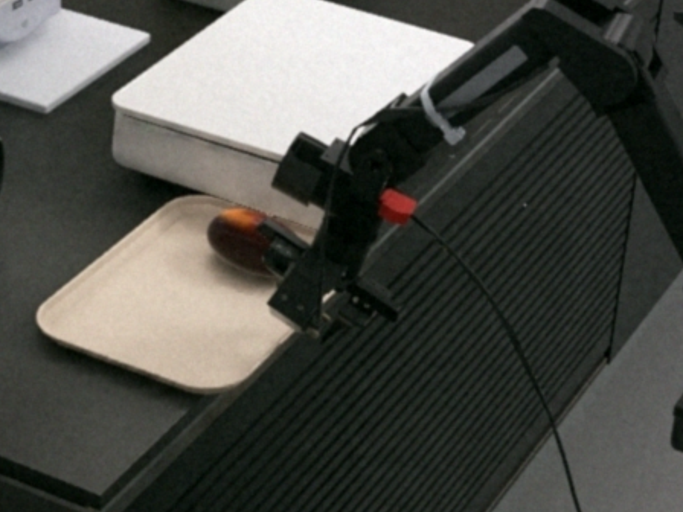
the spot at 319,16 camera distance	2.65m.
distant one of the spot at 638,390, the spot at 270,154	The spot at 638,390.
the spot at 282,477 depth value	2.39m.
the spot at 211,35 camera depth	2.59m.
